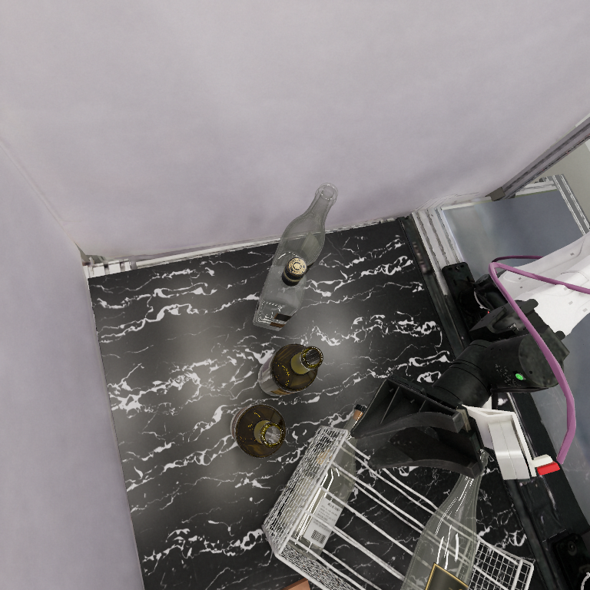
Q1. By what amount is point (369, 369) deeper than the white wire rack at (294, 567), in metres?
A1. 0.27 metres

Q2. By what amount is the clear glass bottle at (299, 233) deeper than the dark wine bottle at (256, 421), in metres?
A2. 0.13 metres

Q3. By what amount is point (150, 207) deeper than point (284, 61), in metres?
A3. 0.23 metres

